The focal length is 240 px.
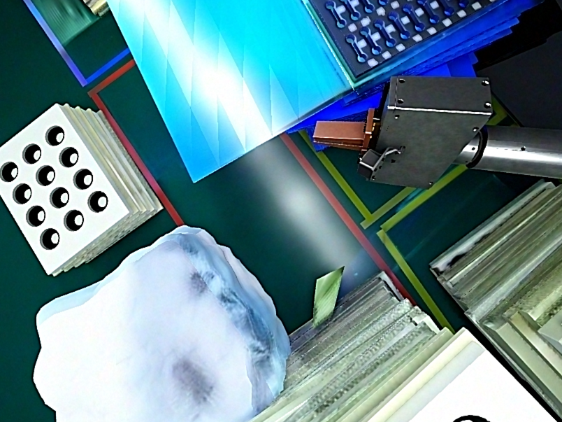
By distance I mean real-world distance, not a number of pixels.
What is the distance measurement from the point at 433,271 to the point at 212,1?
0.677 metres

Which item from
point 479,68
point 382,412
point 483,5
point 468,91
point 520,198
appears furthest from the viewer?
point 479,68

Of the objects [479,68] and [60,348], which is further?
[479,68]

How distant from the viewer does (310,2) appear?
0.331 m

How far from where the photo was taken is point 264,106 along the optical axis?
338 mm

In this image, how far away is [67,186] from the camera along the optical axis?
54.3cm

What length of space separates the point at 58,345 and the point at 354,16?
2.349 feet

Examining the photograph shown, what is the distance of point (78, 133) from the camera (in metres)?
0.548

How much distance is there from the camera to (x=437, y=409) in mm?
232

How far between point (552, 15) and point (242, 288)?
1555 millimetres

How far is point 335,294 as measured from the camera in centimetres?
53.0

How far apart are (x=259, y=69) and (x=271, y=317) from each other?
18.01 inches

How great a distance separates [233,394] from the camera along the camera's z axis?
41.2 cm

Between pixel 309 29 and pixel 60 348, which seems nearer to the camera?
pixel 309 29

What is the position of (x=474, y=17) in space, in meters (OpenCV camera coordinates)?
(0.267, -0.270, 0.322)

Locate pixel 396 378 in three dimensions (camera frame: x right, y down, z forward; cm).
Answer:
(12.1, 17.3, 27.7)

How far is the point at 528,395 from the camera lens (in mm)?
228
